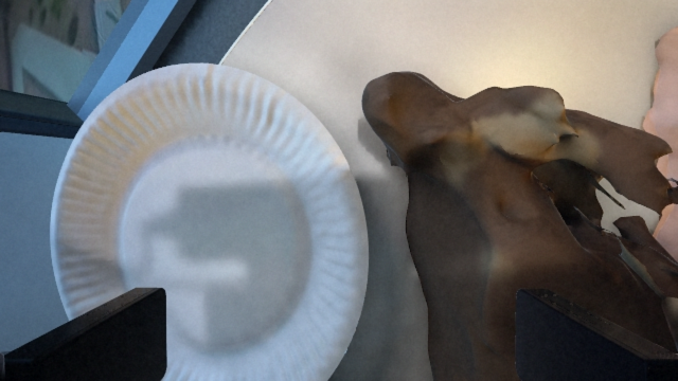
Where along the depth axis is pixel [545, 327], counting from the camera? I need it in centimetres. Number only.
7.6
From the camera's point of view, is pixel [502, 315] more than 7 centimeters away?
yes
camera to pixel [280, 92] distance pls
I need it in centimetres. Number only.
21.4
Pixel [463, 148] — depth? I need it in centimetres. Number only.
16.2
